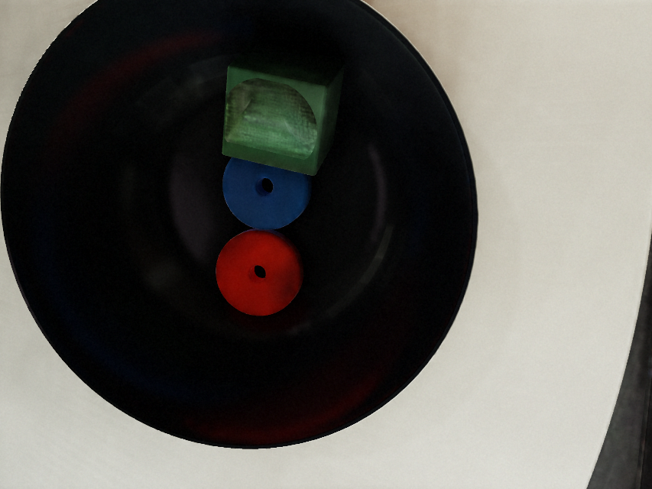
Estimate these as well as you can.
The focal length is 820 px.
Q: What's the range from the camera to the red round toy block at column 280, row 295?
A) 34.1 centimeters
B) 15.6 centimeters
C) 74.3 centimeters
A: A
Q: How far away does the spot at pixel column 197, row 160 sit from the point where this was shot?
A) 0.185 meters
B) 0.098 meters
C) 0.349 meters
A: C
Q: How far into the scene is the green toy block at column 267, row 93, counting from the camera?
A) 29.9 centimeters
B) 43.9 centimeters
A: A
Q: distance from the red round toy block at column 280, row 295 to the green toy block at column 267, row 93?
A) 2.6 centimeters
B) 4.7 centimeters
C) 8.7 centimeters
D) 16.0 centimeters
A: C
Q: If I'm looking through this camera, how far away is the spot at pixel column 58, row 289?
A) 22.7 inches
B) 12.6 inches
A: B
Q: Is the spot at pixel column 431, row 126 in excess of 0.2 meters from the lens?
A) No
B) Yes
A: B
